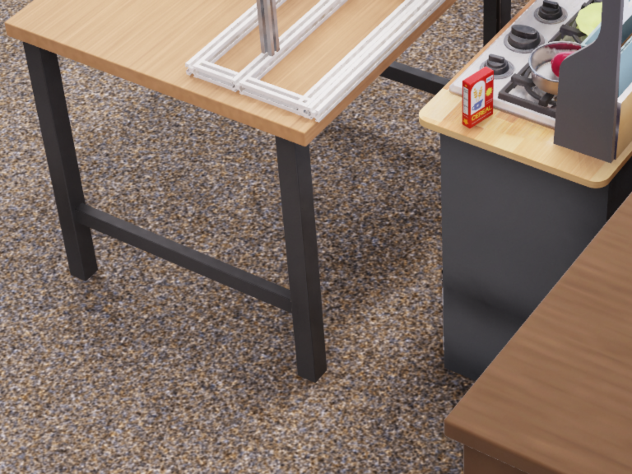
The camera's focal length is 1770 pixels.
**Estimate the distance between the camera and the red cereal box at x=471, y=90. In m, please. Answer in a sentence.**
The red cereal box at x=471, y=90 lies at roughly 2.40m from the camera.

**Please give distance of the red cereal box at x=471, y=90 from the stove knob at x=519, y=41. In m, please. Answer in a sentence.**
Measured in 3D, the distance from the red cereal box at x=471, y=90 to the stove knob at x=519, y=41 is 0.19m.

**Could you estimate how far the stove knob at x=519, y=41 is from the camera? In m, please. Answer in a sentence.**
The picture puts the stove knob at x=519, y=41 at a depth of 2.54m.

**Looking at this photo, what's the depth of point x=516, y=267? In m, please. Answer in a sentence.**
The camera sees point x=516, y=267 at a depth of 2.60m.

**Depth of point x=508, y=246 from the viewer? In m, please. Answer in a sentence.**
The camera sees point x=508, y=246 at a depth of 2.58m.

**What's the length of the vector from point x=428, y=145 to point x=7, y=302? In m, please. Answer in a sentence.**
distance from point x=428, y=145 to point x=7, y=302 is roughly 0.82m

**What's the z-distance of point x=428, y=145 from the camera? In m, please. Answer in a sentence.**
The estimated depth of point x=428, y=145 from the camera is 3.27m.

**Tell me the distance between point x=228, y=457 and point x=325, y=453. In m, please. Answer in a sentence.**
Measured point to point, point x=228, y=457 and point x=325, y=453 are 0.15m apart.

